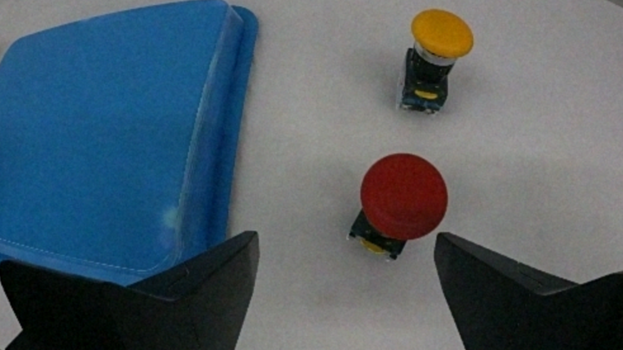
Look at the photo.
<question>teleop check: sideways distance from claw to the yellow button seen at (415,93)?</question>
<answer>5.1 cm right.</answer>
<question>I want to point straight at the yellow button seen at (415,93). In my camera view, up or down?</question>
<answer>Up.</answer>
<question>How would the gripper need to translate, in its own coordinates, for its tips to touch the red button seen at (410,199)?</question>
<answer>2.7 cm right / 0.7 cm up / 2.6 cm forward.</answer>
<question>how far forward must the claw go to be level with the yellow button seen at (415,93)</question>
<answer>11.5 cm.</answer>
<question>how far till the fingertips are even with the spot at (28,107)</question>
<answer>11.7 cm.</answer>
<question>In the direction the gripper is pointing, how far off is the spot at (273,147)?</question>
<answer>12.8 cm.</answer>
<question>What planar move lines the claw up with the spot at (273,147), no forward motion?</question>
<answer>4.5 cm left / 0.7 cm up.</answer>
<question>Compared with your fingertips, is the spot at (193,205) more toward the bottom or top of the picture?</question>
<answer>Top.</answer>
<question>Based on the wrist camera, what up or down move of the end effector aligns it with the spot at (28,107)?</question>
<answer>5.4 cm up.</answer>
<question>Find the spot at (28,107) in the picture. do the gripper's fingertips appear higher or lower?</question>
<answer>Lower.</answer>
